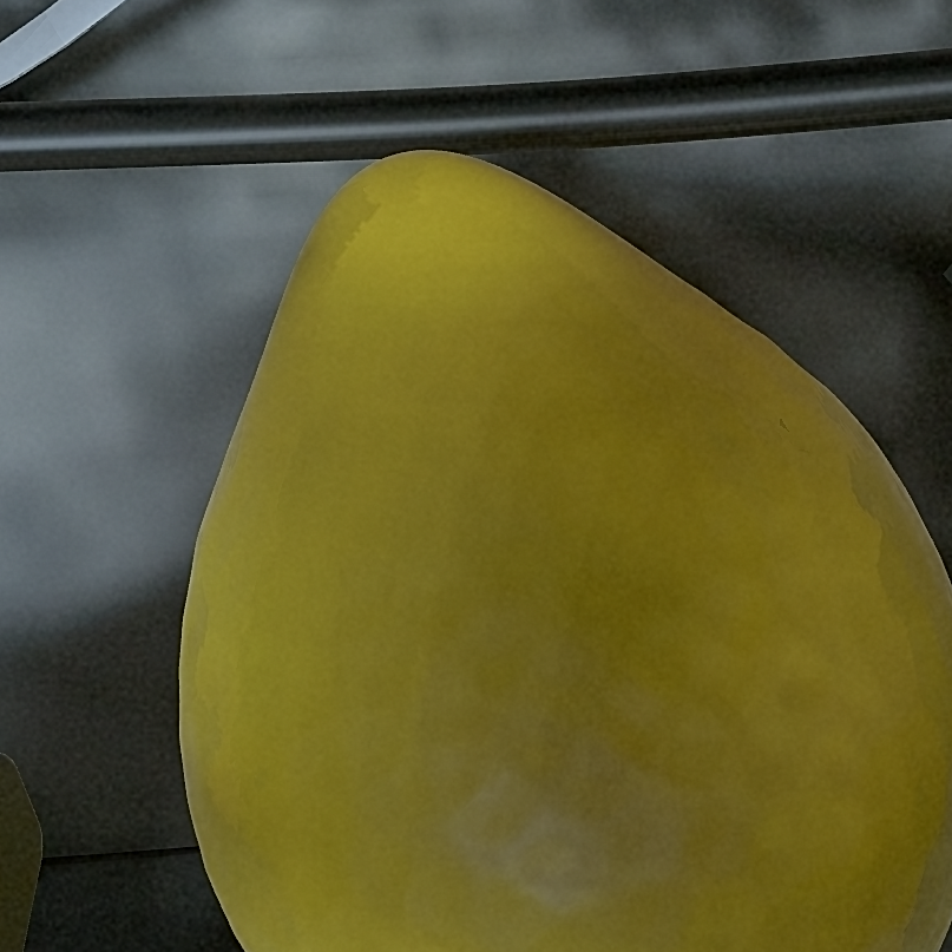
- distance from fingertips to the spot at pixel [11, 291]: 7 centimeters
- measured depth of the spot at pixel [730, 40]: 13 centimeters
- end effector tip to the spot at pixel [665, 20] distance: 7 centimeters
